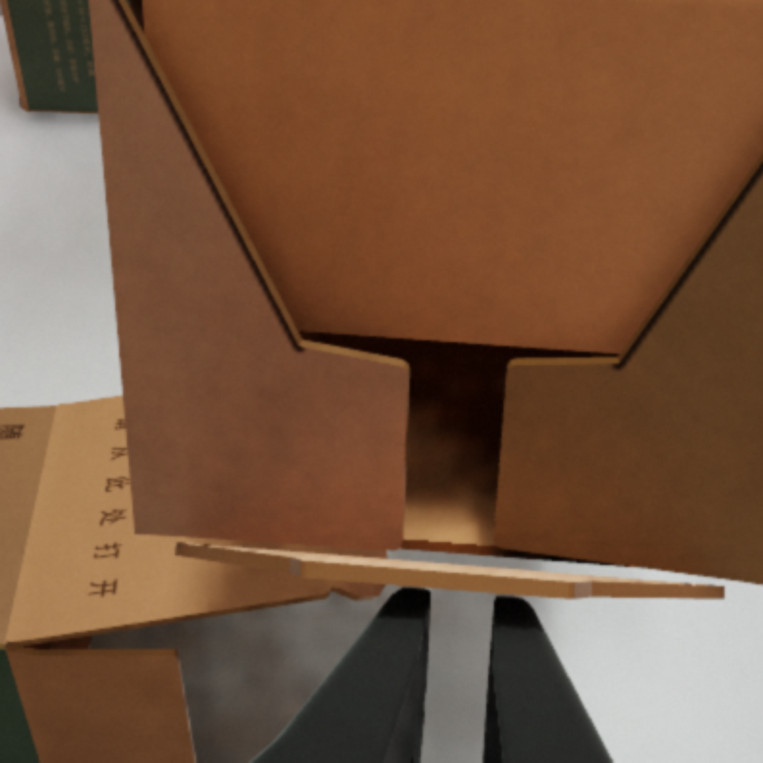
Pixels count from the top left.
Camera distance of the spot at x=410, y=2?
[A] 10.8 cm
[B] 19.2 cm
Answer: [A] 10.8 cm
how far forward must the claw go to be level with the spot at x=308, y=321
[A] 0.9 cm
[B] 8.6 cm
[C] 1.9 cm
[D] 4.1 cm
Answer: [C] 1.9 cm
Determine the lateral and vertical displacement of the end effector required to align it with the spot at x=410, y=2 in the tool frame.
[A] left by 0.6 cm and down by 5.6 cm
[B] left by 0.6 cm and up by 5.6 cm
Answer: [B] left by 0.6 cm and up by 5.6 cm
Give the lateral move that would center the gripper on the spot at x=308, y=321.
Answer: Left by 1.6 cm.
Camera frame question: should the TCP go up or down to point at the spot at x=308, y=321?
[A] down
[B] up
Answer: [B] up
